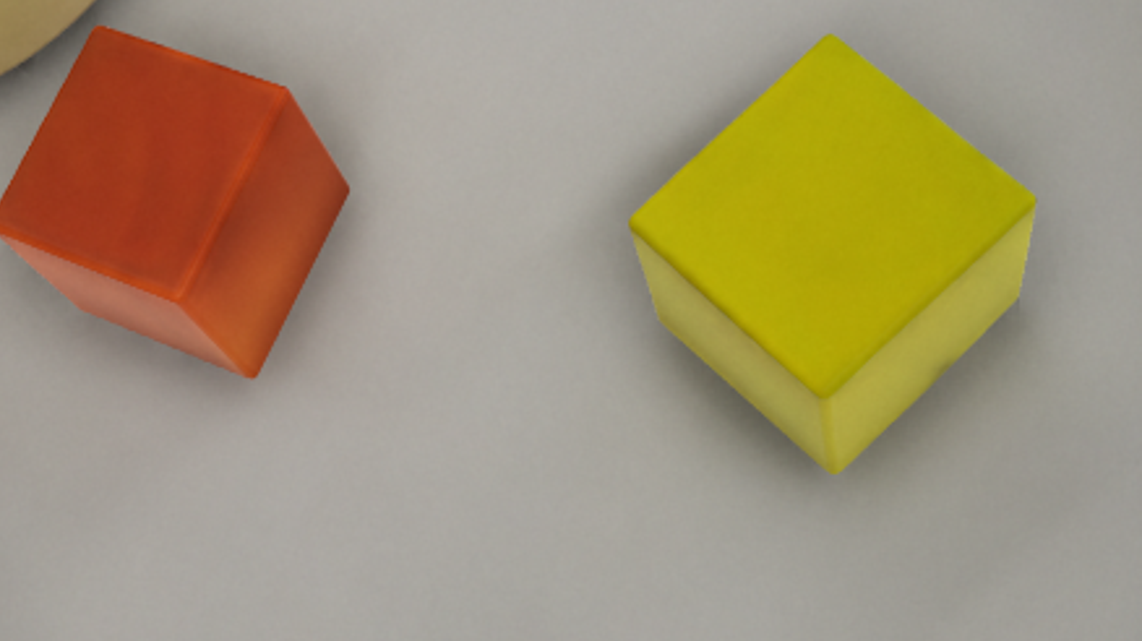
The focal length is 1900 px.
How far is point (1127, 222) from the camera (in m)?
0.223
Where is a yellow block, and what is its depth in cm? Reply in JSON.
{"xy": [830, 230], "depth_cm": 19.9}
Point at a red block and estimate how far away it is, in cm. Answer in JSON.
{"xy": [189, 155], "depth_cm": 22.6}
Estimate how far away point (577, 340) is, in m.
0.237
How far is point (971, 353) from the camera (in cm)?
22.3
